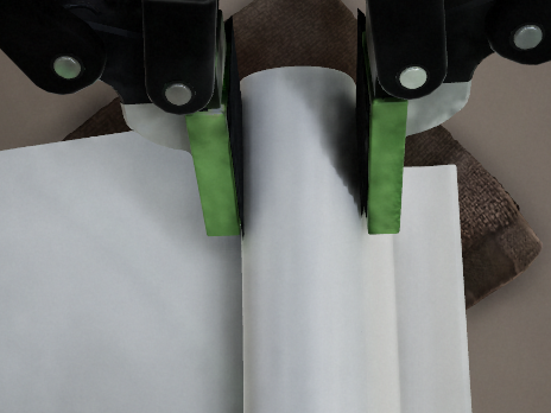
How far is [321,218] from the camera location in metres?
0.172

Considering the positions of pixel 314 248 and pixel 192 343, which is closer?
pixel 314 248

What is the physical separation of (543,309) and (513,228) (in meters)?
0.045

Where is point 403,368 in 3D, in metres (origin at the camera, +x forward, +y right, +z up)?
(0.266, 0.039, -0.049)

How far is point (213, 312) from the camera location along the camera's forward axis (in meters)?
0.197

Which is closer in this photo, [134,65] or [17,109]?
[134,65]

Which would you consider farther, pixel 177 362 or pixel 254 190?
pixel 177 362

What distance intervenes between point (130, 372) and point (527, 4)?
12.1 cm

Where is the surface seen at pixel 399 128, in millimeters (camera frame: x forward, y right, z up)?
(160, 23, 14)

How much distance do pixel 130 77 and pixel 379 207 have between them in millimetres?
56

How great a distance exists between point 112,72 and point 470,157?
257mm

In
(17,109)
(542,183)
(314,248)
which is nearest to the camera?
(314,248)

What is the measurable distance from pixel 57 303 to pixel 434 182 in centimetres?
12.5

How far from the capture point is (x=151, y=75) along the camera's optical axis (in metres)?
0.147

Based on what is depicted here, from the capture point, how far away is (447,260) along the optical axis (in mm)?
272

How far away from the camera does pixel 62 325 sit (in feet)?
0.700

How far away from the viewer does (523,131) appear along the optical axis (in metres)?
0.415

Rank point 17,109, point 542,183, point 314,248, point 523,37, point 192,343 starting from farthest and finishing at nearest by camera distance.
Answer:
point 542,183 > point 17,109 > point 192,343 > point 314,248 > point 523,37

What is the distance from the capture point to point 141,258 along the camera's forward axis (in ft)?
0.679

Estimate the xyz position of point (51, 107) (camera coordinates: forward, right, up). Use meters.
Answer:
(0.333, -0.087, 0.038)

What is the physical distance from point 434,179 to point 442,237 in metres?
0.019

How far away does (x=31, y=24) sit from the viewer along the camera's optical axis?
0.140 meters

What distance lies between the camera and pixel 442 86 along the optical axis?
0.516 ft
